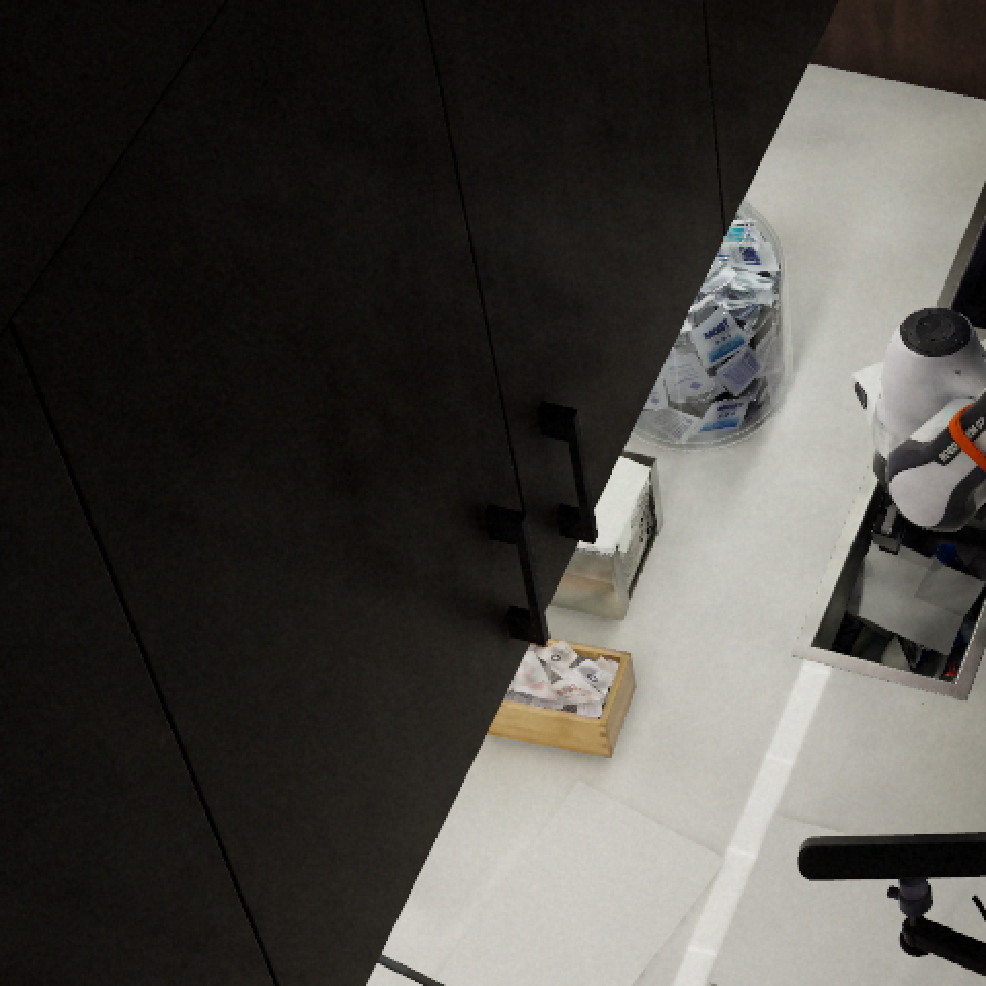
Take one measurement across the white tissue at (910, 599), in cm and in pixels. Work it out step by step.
Actual span ≈ 8.7 cm
Edges: (896, 632), (928, 559)
Span in the image = √((928 - 896)² + (632 - 559)²) = 80 px
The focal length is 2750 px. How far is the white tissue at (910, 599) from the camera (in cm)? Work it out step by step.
Depth = focal length · actual span / span in the image = 2750 · 8.7 / 80 = 299.1 cm
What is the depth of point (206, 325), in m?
1.462
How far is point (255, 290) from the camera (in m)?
1.509
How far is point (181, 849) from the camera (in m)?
1.587
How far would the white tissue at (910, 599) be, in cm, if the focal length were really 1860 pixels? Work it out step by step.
Depth = focal length · actual span / span in the image = 1860 · 8.7 / 80 = 202.3 cm
